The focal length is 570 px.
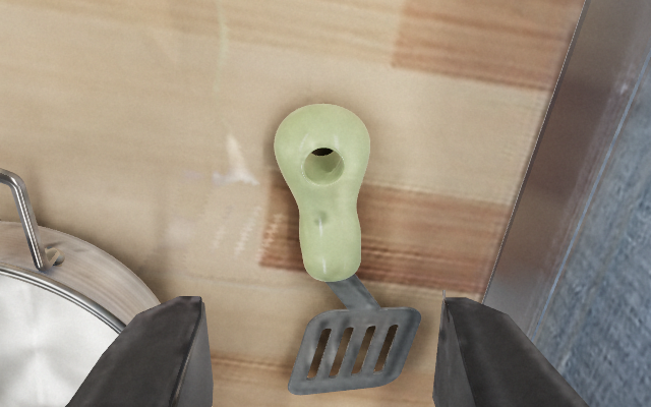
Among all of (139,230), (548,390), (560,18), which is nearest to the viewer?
(548,390)

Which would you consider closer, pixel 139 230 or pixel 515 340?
pixel 515 340

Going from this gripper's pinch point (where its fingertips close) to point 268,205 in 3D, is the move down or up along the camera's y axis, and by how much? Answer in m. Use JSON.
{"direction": "up", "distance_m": 0.026}

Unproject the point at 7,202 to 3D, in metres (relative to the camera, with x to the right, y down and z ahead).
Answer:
(-0.083, 0.000, 0.149)

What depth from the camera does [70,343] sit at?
0.549 feet

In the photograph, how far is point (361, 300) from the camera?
0.157 m

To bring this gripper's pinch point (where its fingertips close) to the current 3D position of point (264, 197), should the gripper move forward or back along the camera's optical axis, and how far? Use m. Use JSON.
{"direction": "forward", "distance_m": 0.043}

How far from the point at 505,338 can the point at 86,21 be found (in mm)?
111

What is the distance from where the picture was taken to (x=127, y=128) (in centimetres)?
14.1

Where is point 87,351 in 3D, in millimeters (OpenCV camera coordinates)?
(-70, 44, 169)

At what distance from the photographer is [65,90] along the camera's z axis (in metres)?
0.137

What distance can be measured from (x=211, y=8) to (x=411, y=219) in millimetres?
74

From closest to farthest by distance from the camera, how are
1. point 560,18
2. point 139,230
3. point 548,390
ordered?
point 548,390, point 560,18, point 139,230

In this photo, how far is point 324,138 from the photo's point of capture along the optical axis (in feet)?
0.412

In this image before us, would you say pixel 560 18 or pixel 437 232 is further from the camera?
pixel 437 232

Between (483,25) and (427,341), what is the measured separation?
0.304 ft

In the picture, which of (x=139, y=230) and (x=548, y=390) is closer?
(x=548, y=390)

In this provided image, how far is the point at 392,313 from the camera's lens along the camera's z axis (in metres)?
0.159

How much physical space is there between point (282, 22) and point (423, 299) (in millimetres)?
87

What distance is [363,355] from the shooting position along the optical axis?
175 millimetres

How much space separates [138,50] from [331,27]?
4.5 centimetres

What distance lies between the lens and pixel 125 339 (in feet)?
0.297

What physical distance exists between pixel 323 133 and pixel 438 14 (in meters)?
0.039

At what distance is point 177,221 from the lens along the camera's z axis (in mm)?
153

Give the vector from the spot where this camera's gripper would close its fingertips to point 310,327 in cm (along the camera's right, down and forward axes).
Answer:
(-0.4, 0.9, 5.2)

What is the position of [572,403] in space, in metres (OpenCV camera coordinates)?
(0.033, 0.027, 0.077)

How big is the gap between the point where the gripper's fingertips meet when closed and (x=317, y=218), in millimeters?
37
